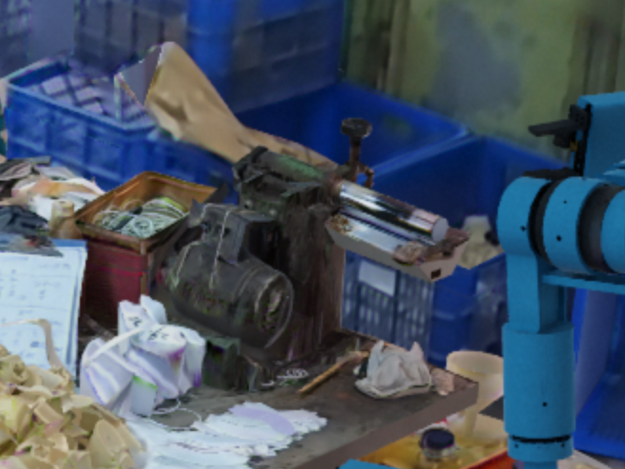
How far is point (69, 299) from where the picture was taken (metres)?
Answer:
I'd say 4.51m.
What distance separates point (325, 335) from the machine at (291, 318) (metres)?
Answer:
Best guess: 0.09m.
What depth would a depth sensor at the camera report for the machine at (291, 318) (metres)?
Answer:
Depth: 4.54m.
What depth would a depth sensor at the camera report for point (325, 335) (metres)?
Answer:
About 4.61m from the camera.
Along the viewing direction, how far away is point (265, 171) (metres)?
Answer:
Depth: 4.57m.
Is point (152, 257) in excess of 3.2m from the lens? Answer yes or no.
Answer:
yes
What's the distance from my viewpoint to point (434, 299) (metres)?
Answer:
6.00m from the camera.
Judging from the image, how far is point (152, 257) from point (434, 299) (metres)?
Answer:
roughly 1.48m
